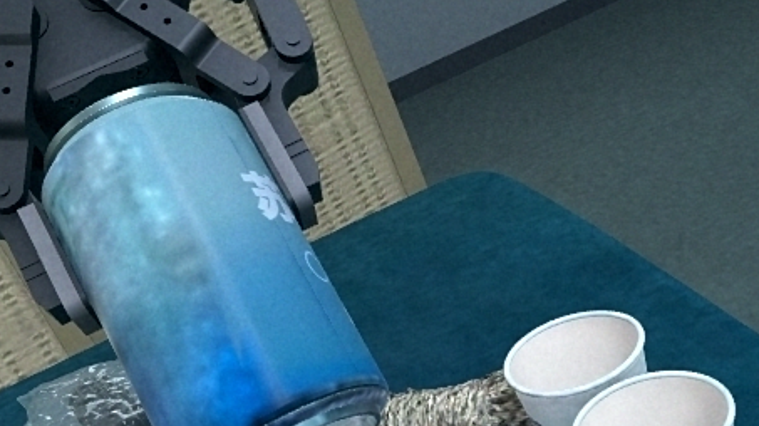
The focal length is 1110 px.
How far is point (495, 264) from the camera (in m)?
0.86
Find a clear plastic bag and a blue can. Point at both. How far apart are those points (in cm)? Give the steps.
Clear plastic bag: pixel (77, 406), depth ≈ 81.9 cm
Blue can: pixel (263, 337), depth ≈ 29.6 cm
Offset in the image plane ≈ 25.0 cm
Depth offset = 81.9 - 29.6 = 52.3 cm
Straight-line distance = √(offset in the image plane² + depth offset²) = √(25.0² + 52.3²) = 58.0 cm
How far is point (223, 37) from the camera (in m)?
1.36
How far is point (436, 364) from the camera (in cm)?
75.8
